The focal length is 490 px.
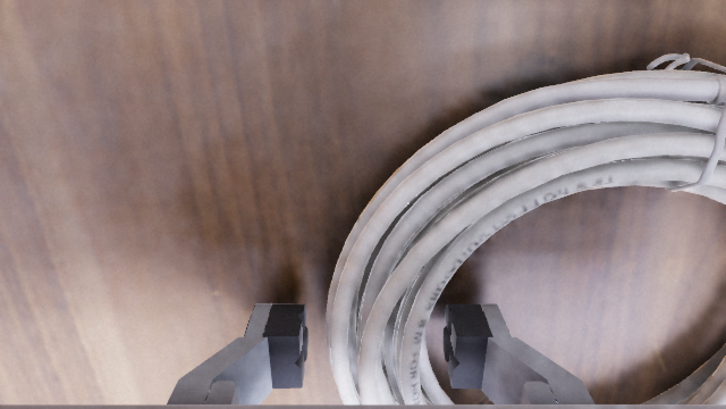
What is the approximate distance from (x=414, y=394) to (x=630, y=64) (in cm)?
10.0

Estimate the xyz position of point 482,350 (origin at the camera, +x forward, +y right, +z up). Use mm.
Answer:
(129, 32, -38)

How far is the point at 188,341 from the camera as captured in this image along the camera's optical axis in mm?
157

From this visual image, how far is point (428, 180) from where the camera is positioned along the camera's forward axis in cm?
11.2

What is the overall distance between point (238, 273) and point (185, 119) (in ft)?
0.156

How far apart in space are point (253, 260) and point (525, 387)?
0.268 ft

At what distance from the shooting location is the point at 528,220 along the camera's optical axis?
14.1 cm

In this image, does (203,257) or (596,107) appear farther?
(203,257)

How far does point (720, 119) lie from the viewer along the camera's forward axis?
0.101 meters

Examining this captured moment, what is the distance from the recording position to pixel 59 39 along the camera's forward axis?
0.120 meters

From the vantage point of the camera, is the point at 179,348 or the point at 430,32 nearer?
the point at 430,32

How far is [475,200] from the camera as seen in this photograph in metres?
0.107

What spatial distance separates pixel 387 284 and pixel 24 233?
107mm

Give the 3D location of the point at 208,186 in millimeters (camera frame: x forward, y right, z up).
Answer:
(136, -43, 5)

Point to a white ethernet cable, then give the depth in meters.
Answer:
(449,218), 0.110 meters

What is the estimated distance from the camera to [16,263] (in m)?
0.145

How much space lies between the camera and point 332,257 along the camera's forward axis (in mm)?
145

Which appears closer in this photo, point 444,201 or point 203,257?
point 444,201
